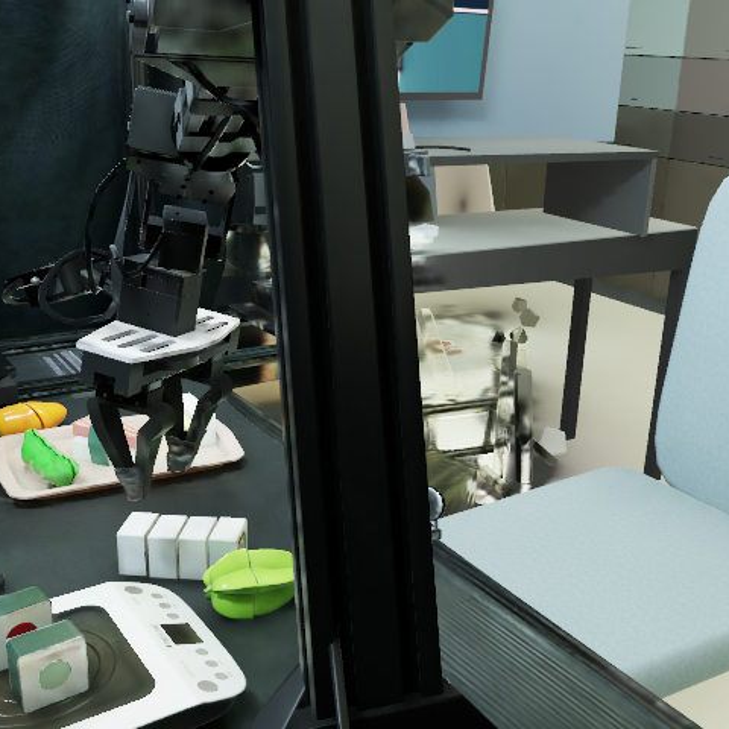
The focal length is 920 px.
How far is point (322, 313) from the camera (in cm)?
27.6
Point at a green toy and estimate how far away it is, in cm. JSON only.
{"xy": [277, 585], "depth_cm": 67.9}
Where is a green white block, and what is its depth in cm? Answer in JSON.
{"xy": [52, 676], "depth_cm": 52.7}
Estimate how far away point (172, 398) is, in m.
0.696
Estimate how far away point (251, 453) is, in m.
0.957
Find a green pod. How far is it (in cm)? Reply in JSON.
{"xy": [53, 463], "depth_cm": 84.4}
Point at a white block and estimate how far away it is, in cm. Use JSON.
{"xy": [204, 529], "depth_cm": 72.6}
